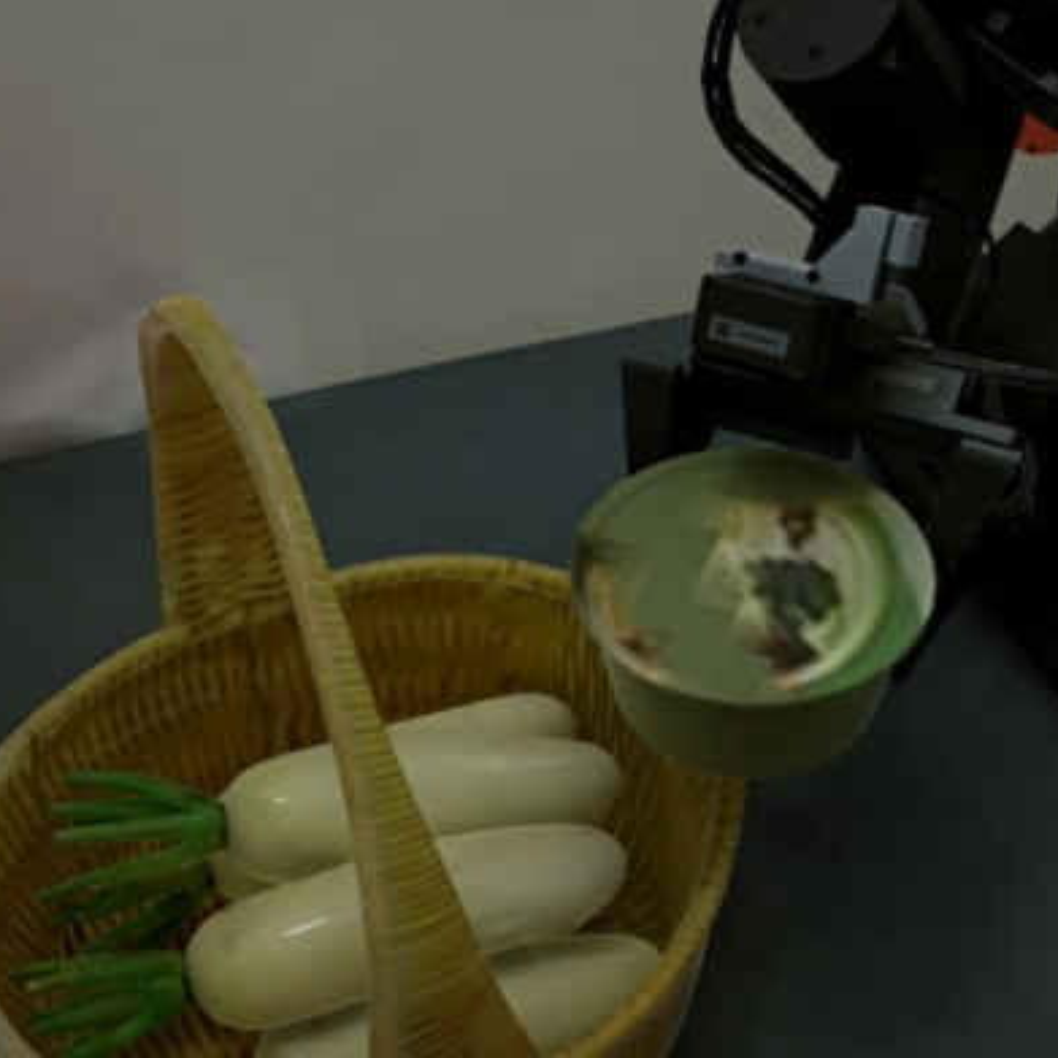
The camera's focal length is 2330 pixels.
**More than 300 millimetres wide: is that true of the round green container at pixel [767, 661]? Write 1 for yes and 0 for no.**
0

